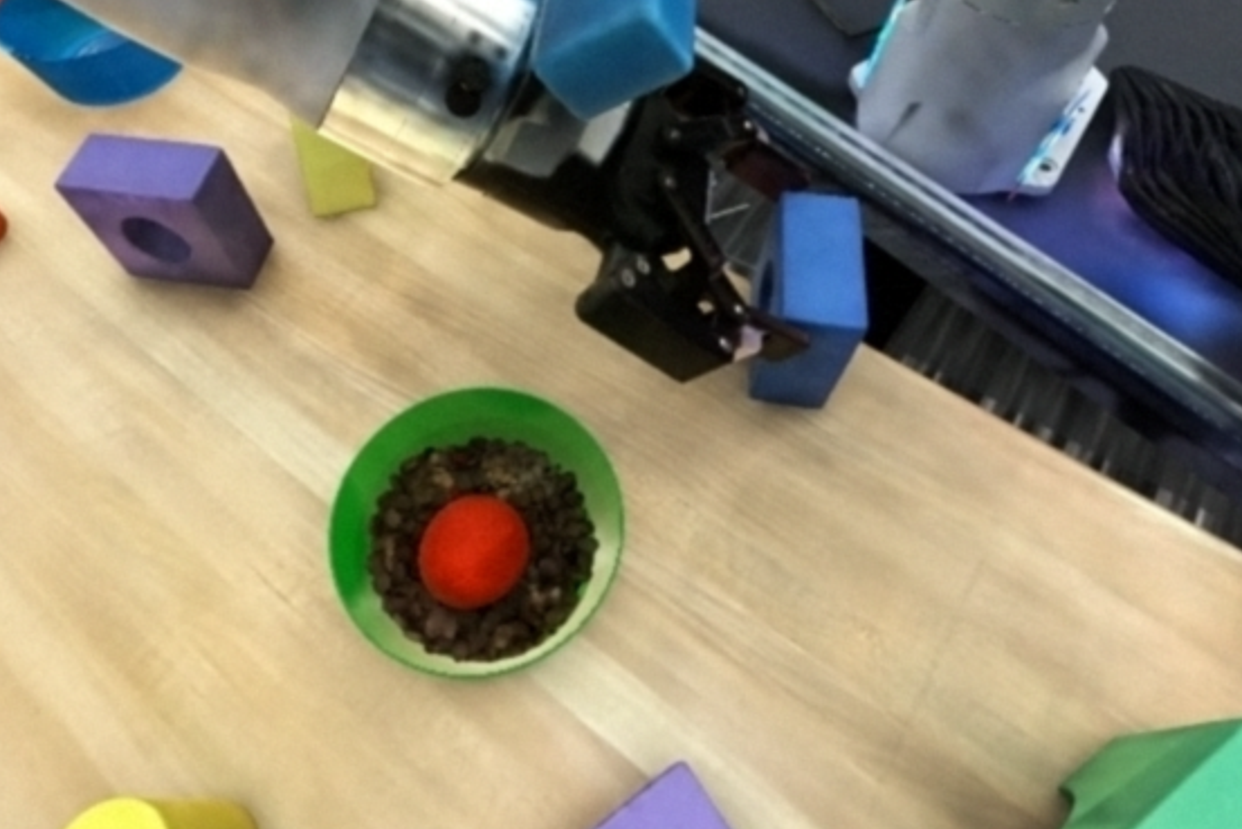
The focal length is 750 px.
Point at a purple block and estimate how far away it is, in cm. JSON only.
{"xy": [162, 198], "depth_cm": 36.8}
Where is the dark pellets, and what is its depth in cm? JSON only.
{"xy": [477, 641], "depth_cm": 30.6}
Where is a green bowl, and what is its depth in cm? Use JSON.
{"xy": [499, 412], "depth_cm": 34.6}
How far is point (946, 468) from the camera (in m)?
0.364
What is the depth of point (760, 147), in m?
0.348
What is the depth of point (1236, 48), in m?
0.691
